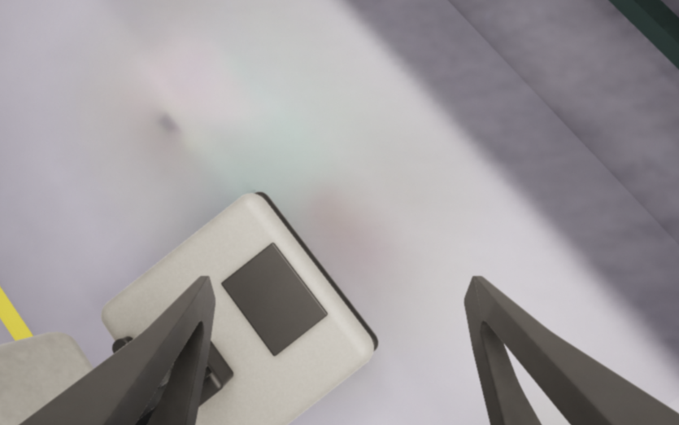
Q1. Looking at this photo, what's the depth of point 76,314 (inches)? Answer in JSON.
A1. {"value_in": 41}

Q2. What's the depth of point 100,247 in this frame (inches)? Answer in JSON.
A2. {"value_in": 42}

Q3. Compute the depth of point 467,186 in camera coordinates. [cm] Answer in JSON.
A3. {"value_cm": 105}

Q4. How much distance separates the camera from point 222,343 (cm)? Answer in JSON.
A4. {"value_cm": 82}

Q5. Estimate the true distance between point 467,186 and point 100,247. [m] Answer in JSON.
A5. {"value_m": 1.04}

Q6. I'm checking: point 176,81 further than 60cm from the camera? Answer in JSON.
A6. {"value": true}

